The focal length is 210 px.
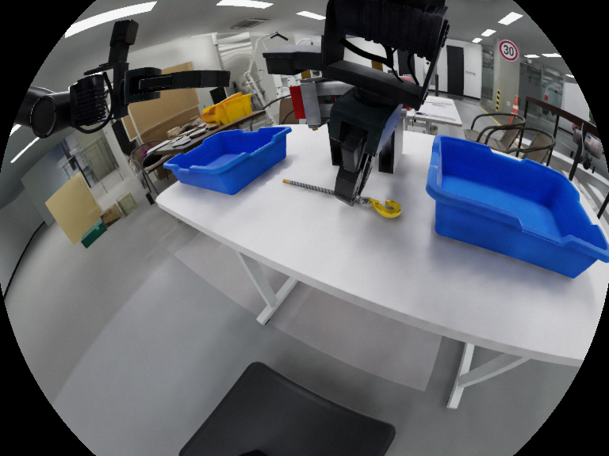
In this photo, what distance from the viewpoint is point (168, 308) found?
3.586 ft

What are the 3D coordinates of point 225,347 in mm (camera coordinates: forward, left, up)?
(885, 388, -586)

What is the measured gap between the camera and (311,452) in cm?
37.9

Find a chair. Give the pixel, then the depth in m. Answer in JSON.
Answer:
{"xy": [475, 136], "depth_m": 1.351}

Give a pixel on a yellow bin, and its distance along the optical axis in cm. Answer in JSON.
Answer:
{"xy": [235, 112], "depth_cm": 129.9}

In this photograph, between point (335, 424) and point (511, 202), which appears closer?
point (511, 202)

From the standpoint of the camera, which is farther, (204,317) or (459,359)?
(204,317)

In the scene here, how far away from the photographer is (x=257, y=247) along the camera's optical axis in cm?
29.3

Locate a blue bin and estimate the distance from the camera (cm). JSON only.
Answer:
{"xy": [228, 150], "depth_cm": 63.6}

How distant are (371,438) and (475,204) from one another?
0.682 metres

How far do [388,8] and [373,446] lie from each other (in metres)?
0.857

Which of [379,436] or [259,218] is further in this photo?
[379,436]

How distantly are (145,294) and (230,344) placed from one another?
33.70 inches

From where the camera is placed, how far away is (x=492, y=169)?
28.5 centimetres

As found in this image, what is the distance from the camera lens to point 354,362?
0.758 metres

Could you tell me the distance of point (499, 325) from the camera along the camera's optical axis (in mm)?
139

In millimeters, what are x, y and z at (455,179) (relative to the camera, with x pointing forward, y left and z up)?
(337, -295, 95)

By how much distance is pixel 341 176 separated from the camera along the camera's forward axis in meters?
0.255

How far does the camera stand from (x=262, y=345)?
87.9cm

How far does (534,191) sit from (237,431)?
1.016 meters

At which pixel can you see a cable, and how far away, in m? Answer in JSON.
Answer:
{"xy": [364, 201], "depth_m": 0.313}
